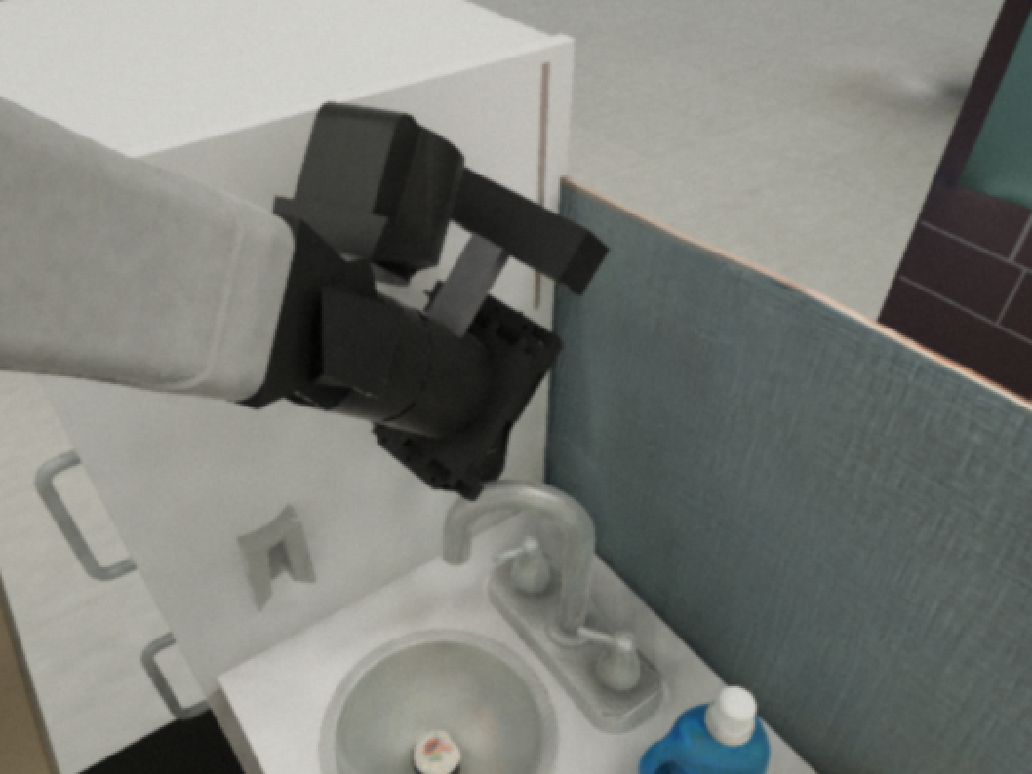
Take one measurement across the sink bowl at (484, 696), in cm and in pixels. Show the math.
True size ≈ 16.0 cm
Opposite edges: (317, 745), (557, 745)
Size in the image = 557 − 317 = 240 px
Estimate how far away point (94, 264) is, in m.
0.176
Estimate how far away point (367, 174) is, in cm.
30.2
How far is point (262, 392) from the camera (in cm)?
23.5
